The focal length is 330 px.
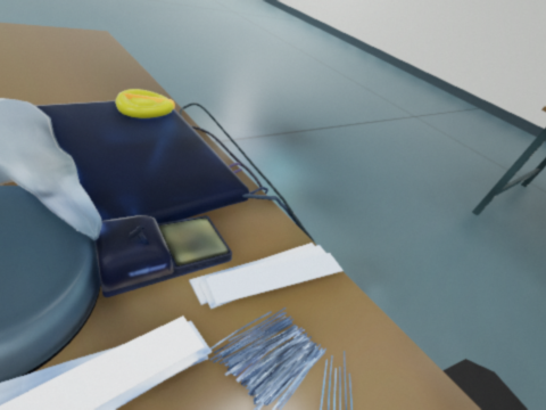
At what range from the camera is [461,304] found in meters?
1.615

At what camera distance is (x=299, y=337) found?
13.90 inches

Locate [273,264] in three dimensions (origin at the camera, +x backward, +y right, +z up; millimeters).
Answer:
(-416, 0, -74)

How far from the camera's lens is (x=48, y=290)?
279 millimetres

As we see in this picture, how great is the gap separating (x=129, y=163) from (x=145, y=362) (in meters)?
0.284

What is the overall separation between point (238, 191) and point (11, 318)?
0.302 meters

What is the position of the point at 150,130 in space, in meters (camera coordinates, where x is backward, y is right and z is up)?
(-0.542, -0.204, 0.124)

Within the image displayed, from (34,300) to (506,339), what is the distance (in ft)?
5.959

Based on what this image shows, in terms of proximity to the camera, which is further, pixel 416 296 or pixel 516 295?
pixel 516 295

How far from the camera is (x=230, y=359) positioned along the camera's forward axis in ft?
1.030

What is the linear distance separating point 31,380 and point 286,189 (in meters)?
1.719

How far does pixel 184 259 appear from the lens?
14.69 inches

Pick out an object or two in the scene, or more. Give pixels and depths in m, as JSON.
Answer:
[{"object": "wide white strips", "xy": [280, 278], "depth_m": 0.401}, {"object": "white plastic bag", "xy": [21, 133], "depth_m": 0.415}, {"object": "dark box", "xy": [124, 242], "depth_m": 0.333}]

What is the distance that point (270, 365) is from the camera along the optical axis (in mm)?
320

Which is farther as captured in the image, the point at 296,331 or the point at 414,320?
the point at 414,320

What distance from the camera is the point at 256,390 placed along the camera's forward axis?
11.60 inches

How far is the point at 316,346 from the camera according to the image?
354 millimetres

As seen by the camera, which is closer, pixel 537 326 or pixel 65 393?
pixel 65 393
